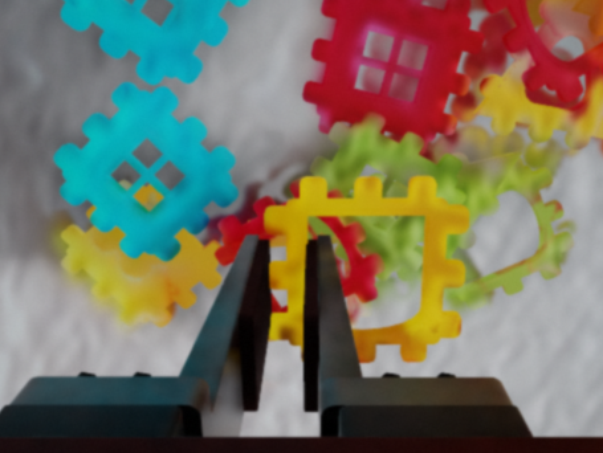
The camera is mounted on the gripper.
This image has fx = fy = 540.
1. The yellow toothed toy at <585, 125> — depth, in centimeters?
18 cm from the camera.
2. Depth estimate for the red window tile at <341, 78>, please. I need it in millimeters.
About 182 mm from the camera.
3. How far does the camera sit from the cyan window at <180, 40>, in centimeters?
That's 18 cm.
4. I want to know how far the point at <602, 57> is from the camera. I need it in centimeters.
Somewhere near 17 cm.
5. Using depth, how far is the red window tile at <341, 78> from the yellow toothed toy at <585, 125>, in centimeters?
Around 9 cm.
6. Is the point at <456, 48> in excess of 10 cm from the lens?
Yes
